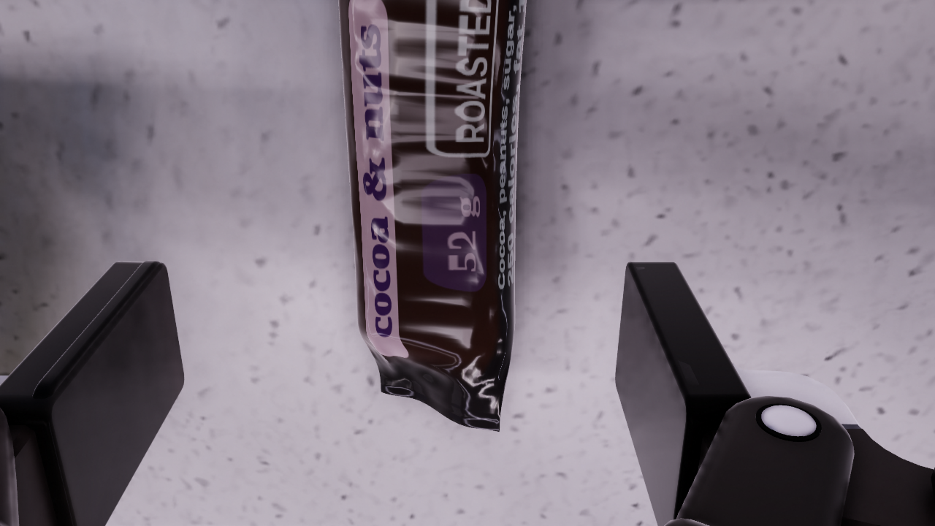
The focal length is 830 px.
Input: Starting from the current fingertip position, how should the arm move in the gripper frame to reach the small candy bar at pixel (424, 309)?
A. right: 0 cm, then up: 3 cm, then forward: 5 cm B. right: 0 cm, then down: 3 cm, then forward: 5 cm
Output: B
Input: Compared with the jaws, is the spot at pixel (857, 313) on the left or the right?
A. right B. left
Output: A
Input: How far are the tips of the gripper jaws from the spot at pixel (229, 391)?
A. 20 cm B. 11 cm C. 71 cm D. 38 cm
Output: B
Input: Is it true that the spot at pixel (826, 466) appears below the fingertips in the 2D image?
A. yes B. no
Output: A
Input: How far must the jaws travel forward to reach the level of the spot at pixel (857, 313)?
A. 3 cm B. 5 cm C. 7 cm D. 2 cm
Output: C
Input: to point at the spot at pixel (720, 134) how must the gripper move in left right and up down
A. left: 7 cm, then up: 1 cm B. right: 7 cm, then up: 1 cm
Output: B
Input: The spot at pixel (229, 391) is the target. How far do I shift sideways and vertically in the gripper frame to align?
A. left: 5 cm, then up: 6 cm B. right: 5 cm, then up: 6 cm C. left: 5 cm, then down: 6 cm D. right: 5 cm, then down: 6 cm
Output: C
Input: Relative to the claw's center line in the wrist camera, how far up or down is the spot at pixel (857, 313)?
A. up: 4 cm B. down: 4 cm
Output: B
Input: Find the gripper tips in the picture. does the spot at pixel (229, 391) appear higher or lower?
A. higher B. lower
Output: B
